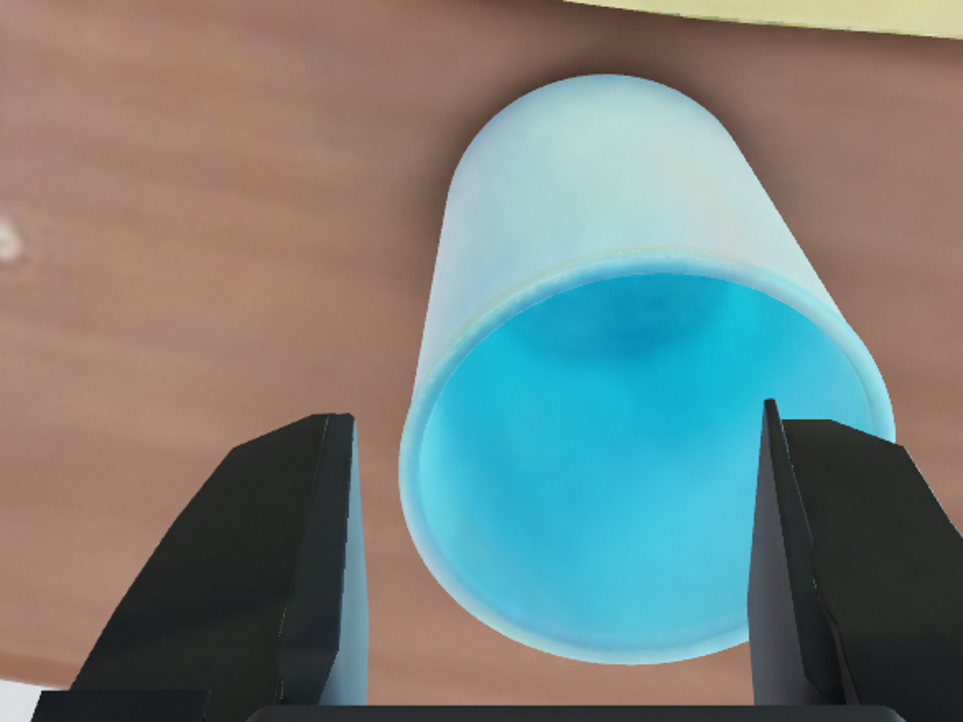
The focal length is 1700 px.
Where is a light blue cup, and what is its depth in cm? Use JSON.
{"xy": [563, 426], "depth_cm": 21.3}
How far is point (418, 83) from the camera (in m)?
0.21
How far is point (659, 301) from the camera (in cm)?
22.6
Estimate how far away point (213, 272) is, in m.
0.22
